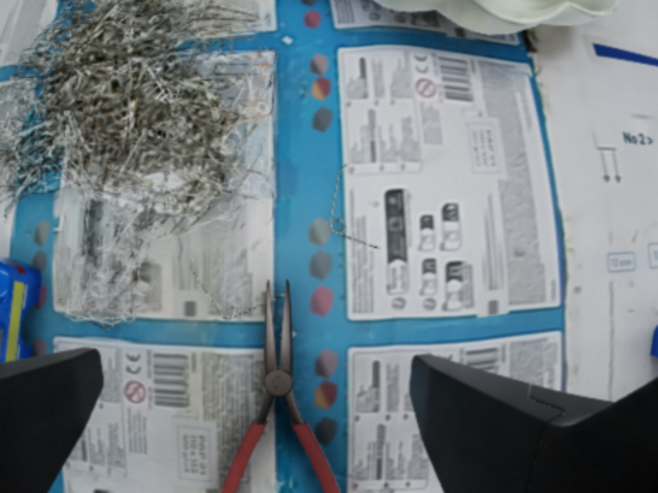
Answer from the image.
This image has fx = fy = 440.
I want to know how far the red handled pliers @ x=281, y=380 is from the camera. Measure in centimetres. 17.5 cm
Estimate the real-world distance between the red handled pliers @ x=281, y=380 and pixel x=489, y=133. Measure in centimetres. 15.3 cm
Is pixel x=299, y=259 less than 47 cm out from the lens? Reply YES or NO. YES
